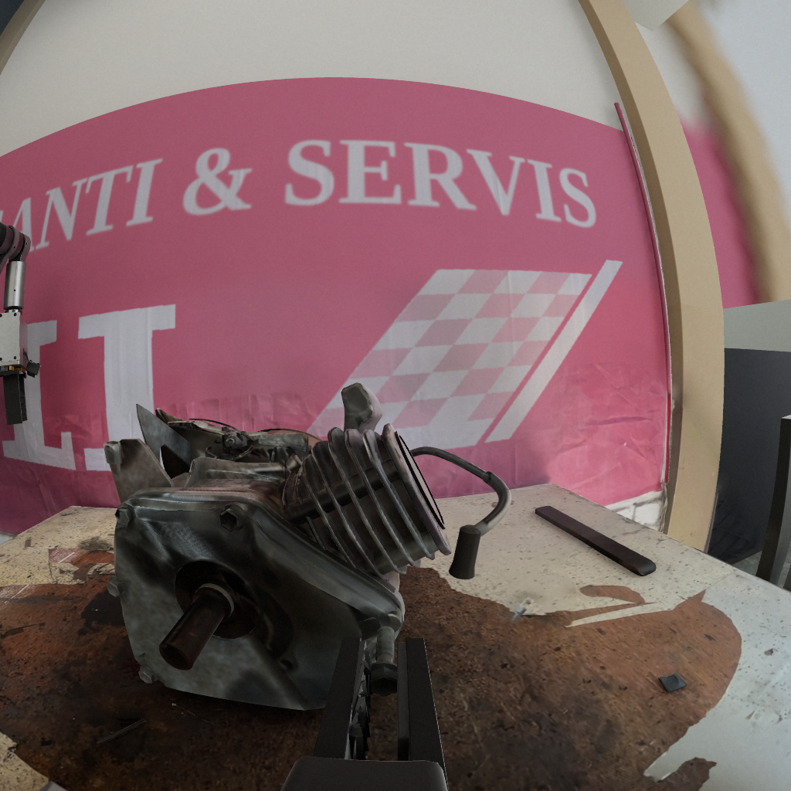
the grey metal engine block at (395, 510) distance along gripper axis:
9.8 cm
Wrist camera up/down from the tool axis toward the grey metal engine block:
up
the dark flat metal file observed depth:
45.0 cm
